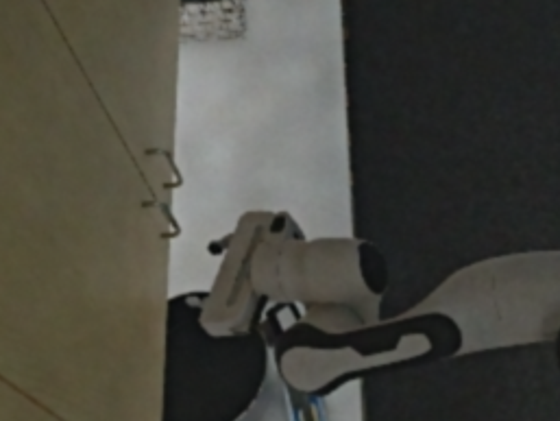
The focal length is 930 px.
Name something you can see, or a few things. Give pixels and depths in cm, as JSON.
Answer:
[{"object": "blue box", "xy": [310, 409], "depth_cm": 153.7}]

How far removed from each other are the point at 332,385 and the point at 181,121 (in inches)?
31.75

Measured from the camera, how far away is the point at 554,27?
285.4 centimetres

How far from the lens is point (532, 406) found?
236.0 cm

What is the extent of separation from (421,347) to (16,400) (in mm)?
528

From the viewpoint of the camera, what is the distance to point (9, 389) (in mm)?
782

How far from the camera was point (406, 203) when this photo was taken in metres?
2.66

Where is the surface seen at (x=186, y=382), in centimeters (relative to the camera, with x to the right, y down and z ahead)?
(-16.1, 29.5, 160.9)

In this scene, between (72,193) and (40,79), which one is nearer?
(40,79)

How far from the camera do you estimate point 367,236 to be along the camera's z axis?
263.2 cm

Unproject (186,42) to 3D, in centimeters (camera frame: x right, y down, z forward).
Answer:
(-19.1, -34.3, 190.3)

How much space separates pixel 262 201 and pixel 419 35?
4.464 ft

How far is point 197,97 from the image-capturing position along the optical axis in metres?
1.88

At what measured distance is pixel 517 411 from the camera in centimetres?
236.1

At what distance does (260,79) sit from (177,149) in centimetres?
22.1

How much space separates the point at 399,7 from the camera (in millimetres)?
2969
